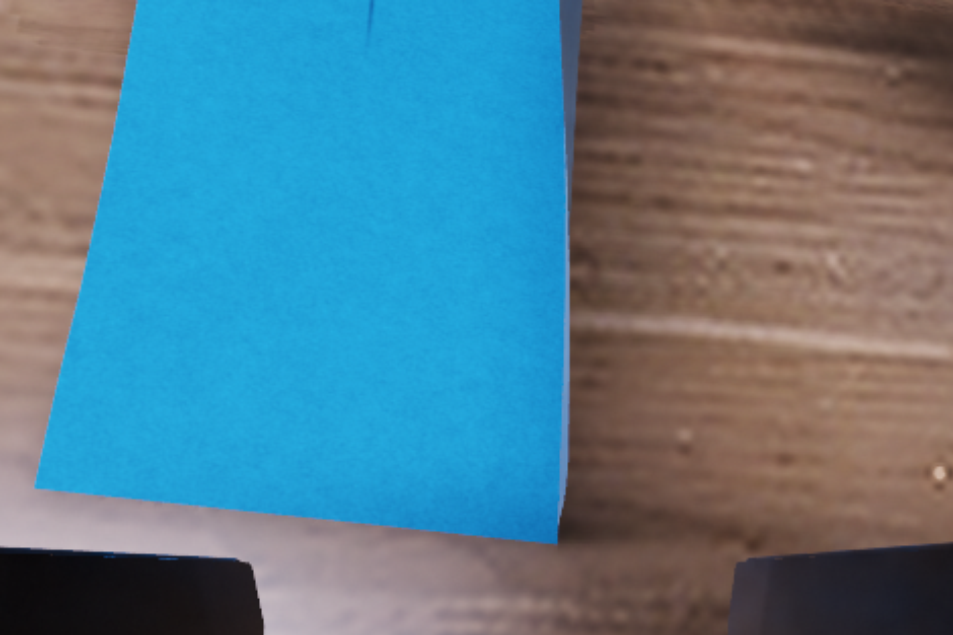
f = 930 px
the blue folded card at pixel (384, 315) left or right of hand:
Left
gap fingertips the spot at pixel (562, 207):
0.192 metres
range to the blue folded card:
0.270 metres
remaining gripper advance to the spot at pixel (207, 305):
0.150 metres
lateral correction for the spot at pixel (339, 569):
Left
the spot at pixel (207, 305) left-right relation to gripper:
Left
